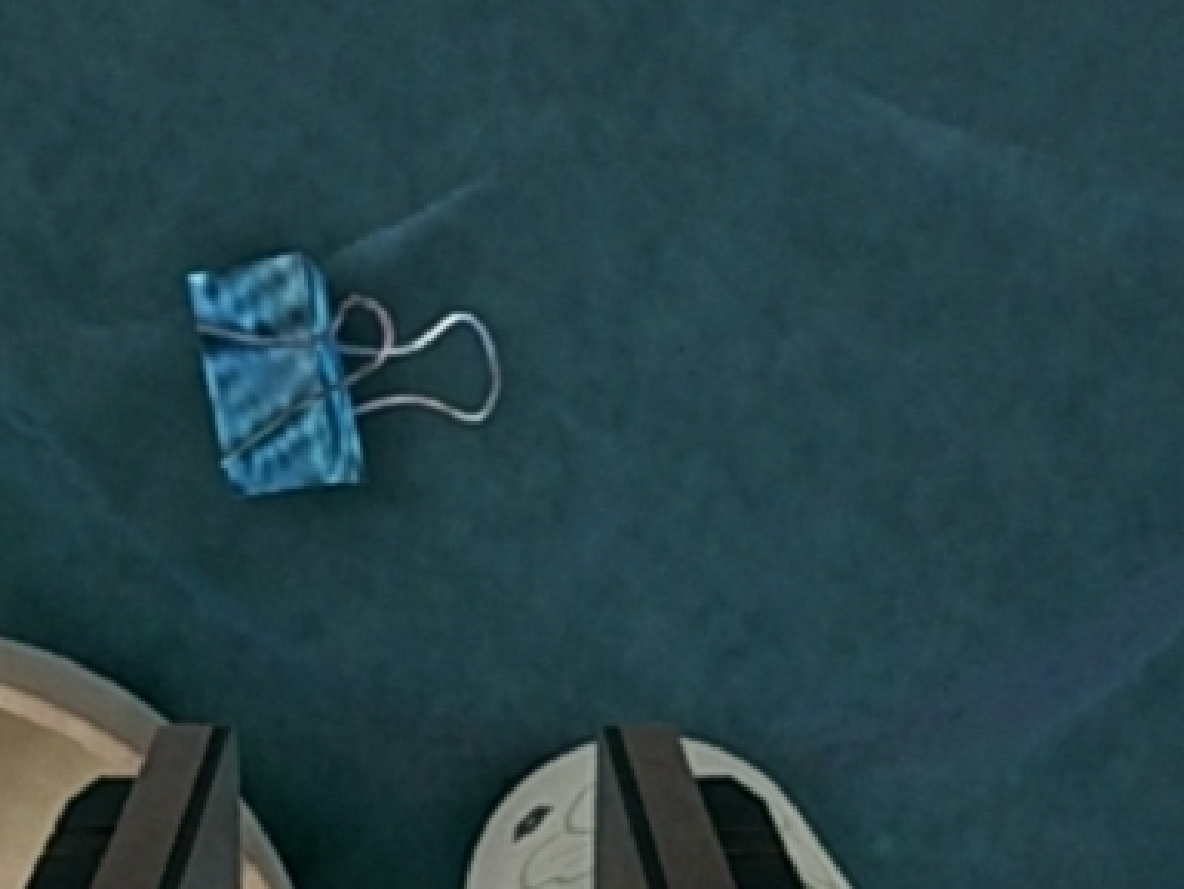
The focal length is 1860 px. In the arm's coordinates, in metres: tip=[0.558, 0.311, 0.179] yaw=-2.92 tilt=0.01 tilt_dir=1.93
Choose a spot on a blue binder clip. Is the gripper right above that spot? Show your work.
Blue binder clip: pixel (287, 370)
Spot straight below the gripper: (421, 529)
Gap right in the picture ≈ -0.018 m
Gap up in the picture ≈ 0.026 m
Picture right, in the arm's axes = (cos(yaw), sin(yaw)) = (cos(-2.92), sin(-2.92)) = (-0.976, -0.220)
Picture up, in the arm's axes = (-sin(yaw), cos(yaw)) = (0.220, -0.976)
Move = gap right × picture right + gap up × picture up = -0.018 × (-0.976, -0.220) + 0.026 × (0.220, -0.976) = (0.023, -0.021) m
Goal = tip + move = (0.558, 0.311) + (0.023, -0.021) = (0.581, 0.290) m
Length of the move = √(0.023² + (-0.021)²) = 0.031 m
Lined up (within 0.02 m)? 0.031 ≥ 0.02, so no
